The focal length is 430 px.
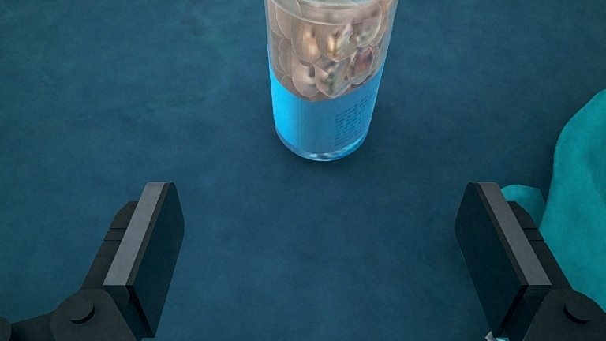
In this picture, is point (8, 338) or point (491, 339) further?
point (491, 339)

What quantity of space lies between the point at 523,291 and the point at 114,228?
10.1cm

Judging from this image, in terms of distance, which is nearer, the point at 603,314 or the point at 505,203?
the point at 603,314

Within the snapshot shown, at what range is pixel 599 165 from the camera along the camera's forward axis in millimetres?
203

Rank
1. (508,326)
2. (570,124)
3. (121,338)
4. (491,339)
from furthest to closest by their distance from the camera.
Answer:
(570,124) > (491,339) > (508,326) > (121,338)

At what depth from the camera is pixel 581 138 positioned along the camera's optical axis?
20.7cm

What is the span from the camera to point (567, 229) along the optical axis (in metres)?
0.178

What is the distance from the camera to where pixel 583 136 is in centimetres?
20.8

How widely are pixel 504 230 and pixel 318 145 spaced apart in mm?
111

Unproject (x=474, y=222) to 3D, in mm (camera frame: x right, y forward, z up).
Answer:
(48, 119, -15)

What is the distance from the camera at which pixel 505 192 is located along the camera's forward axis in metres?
0.197

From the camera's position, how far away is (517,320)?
98mm

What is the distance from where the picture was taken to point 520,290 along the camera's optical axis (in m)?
0.095

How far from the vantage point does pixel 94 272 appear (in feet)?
0.330

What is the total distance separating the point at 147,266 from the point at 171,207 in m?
0.023

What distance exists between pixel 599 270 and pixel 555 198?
0.033 meters

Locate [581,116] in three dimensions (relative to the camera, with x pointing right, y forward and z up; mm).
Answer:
(139, 213, 27)
